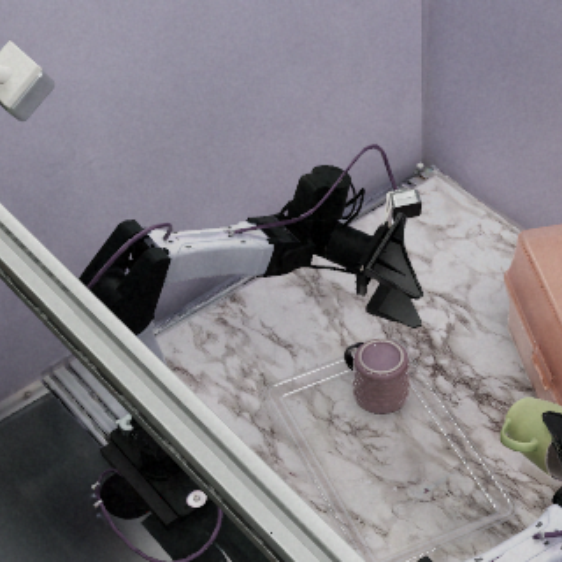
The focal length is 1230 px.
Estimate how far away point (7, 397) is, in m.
1.990
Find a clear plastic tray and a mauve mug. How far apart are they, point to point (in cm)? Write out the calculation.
Clear plastic tray: pixel (387, 508), depth ~ 179.6 cm
Mauve mug: pixel (390, 380), depth ~ 186.4 cm
Difference in the image plane ~ 18.2 cm
Depth difference = 186.4 - 179.6 = 6.8 cm
Distance = sqrt(difference in the image plane**2 + depth difference**2) = sqrt(18.2**2 + 6.8**2) = 19.4 cm
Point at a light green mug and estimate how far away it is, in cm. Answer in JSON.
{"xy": [533, 427], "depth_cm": 152.5}
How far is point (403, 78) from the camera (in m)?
2.215
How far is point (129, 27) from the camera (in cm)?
176.0
